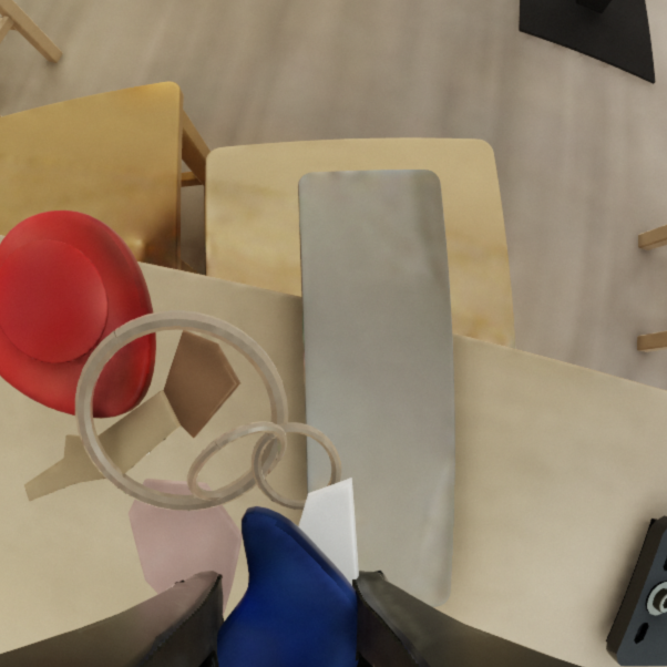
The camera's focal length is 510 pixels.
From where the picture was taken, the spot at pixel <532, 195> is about 977 millimeters away.
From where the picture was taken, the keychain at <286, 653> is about 61 millimeters away.
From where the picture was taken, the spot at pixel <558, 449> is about 196 millimeters away.
